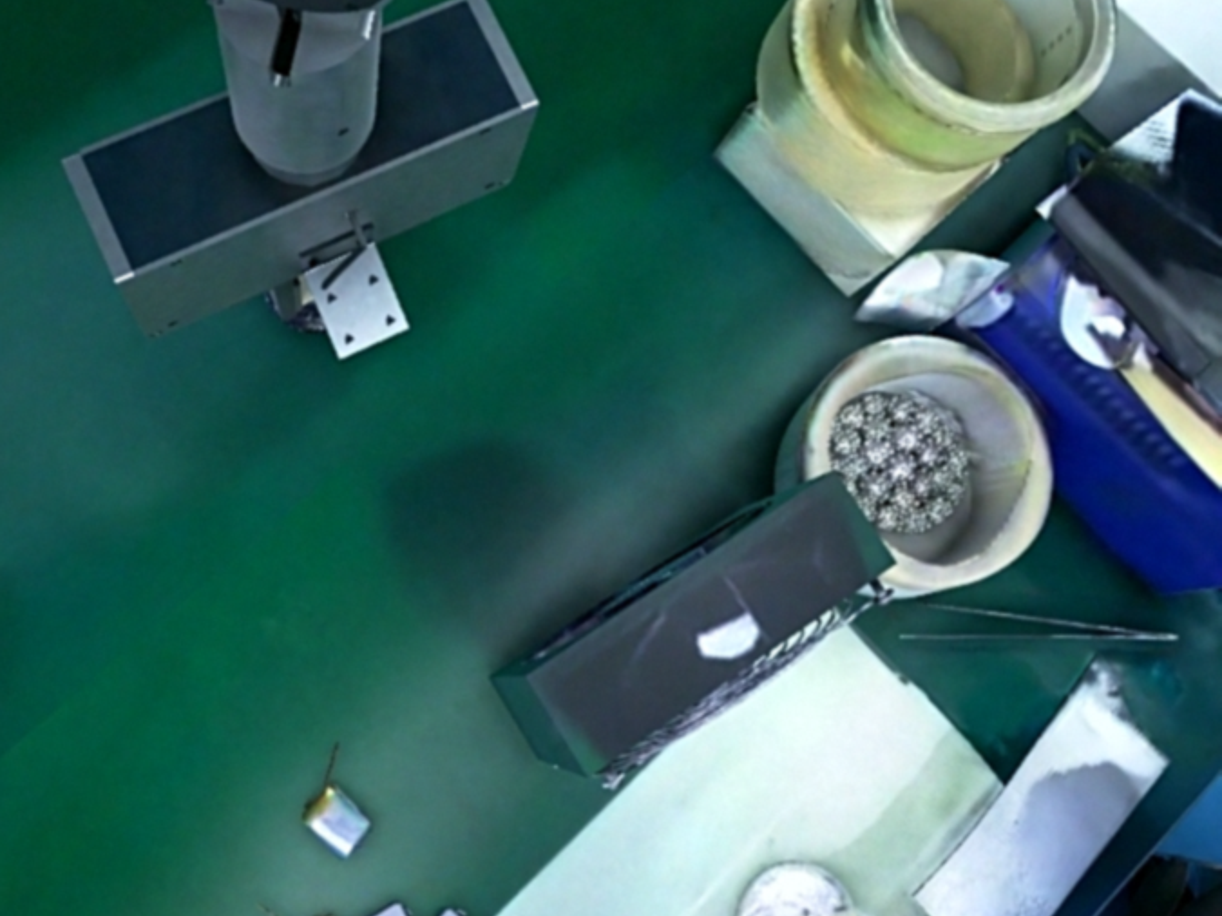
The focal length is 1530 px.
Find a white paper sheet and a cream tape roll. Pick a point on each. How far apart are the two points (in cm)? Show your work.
White paper sheet: pixel (1092, 725), depth ≈ 64.5 cm
Cream tape roll: pixel (1036, 114), depth ≈ 54.4 cm
Gap in the image plane ≈ 25.4 cm
Depth gap = 64.5 − 54.4 = 10.1 cm
Distance = √(gap in the image plane² + depth gap²) = √(25.4² + 10.1²) = 27.3 cm
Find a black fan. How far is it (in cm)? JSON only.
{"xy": [755, 574], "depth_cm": 51.9}
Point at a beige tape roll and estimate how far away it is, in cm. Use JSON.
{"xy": [806, 87], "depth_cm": 58.6}
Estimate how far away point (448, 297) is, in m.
0.66
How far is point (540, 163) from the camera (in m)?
0.68
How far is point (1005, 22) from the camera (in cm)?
60.6
